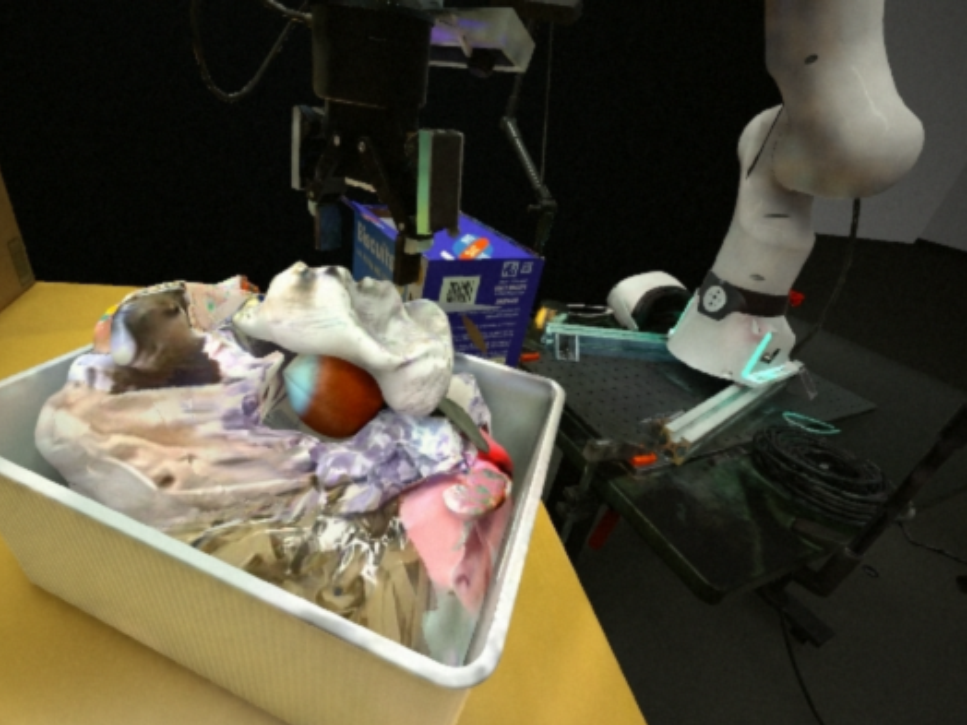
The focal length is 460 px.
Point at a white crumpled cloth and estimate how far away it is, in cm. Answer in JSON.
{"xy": [368, 329], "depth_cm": 36.3}
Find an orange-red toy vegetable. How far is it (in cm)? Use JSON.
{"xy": [327, 403], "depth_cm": 34.2}
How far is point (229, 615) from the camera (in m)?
0.26
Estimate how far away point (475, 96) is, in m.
2.02
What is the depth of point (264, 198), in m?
2.09
